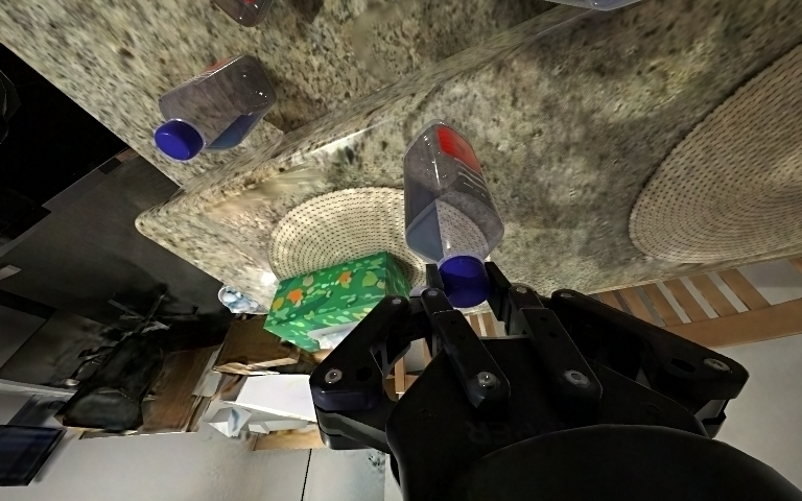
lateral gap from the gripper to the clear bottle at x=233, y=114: 0.214m left
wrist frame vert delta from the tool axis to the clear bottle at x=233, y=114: 0.121m up
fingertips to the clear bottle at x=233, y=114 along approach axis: 0.132m
